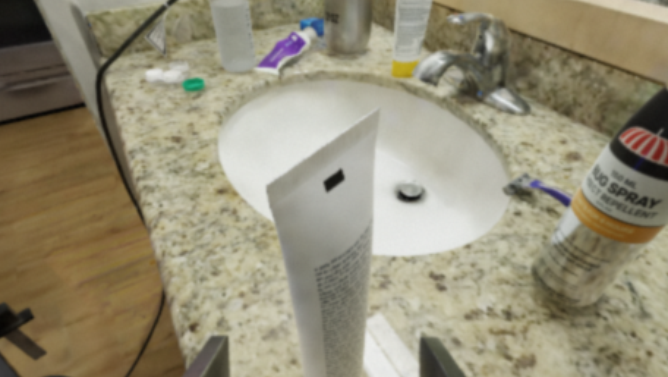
### I want to know how far the metal cup at (343, 2) is from the camera. [centimeters] Leave out the unit.
61.7

### Is the faucet at (491, 79) more distant from the camera than 100 cm? Yes or no?
No

### distance from camera to the white tube at (318, 279) (centimeters)? Leave out the unit.
13.8

### The translucent bottle at (238, 57) is how far from the camera (centimeters)? Leave out the unit.
60.7

### Pixel (435, 31) vs the insect repellent spray can at (624, 195): is the first one farther from the camera? Yes or no?
Yes

### What is the distance between pixel (431, 247) and the metal cup at (343, 2), measured point to point (centimeters)? Leave out the unit.
41.9

### So how far away from us is pixel (30, 348) in this picture (centimeters)? Leave out the unit.
53.1

### Looking at this photo, what's the depth of pixel (122, 203) (centimeters)? Leave out the unit.
160.1

